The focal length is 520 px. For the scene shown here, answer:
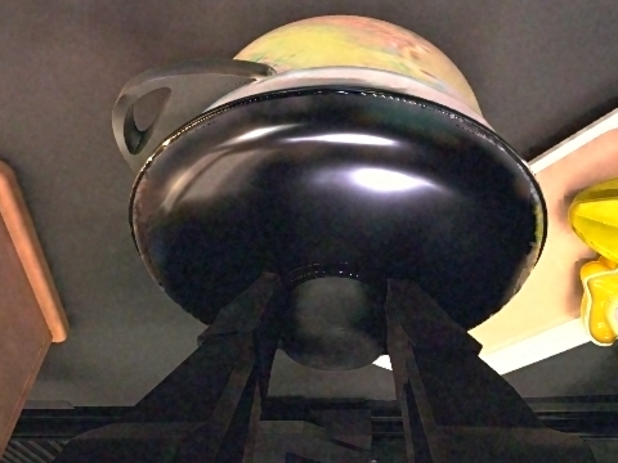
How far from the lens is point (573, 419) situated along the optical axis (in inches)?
16.63

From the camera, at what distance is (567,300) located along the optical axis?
0.959ft

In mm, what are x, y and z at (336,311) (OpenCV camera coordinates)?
(7, 20, 128)

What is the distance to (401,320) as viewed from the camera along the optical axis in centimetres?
11.8

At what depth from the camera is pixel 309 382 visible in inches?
15.57

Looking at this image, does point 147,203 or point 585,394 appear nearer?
point 147,203

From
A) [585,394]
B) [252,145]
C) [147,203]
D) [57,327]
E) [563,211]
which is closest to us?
[252,145]

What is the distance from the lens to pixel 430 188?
11.5 cm

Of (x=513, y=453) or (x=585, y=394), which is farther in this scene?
(x=585, y=394)

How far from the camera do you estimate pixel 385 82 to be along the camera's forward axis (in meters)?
0.130

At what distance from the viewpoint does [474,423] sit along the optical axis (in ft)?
0.287

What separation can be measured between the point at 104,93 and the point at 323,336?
0.136 m

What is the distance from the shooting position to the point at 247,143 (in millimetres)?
113

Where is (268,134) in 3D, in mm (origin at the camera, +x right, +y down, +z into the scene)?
(-9, -21, 111)

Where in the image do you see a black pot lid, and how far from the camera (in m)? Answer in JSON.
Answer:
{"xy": [344, 211], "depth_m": 0.120}

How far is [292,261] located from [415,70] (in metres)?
0.065

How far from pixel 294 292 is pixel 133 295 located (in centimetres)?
19.9
